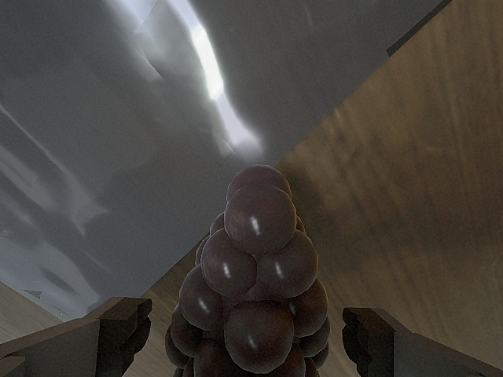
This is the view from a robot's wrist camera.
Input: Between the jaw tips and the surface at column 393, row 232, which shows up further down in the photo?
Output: The jaw tips
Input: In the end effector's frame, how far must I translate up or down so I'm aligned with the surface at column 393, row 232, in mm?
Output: 33 mm up
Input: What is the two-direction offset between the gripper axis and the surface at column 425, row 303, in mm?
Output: 107 mm to the right / 13 mm down
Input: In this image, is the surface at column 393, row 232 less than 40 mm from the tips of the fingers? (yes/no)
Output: No
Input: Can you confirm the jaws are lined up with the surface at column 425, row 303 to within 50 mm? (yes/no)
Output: No
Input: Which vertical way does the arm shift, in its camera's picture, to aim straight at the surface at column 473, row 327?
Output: Down
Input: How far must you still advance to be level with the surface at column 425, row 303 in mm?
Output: Around 36 mm
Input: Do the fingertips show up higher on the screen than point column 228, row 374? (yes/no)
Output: Yes
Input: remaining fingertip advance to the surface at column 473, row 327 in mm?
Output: Around 44 mm
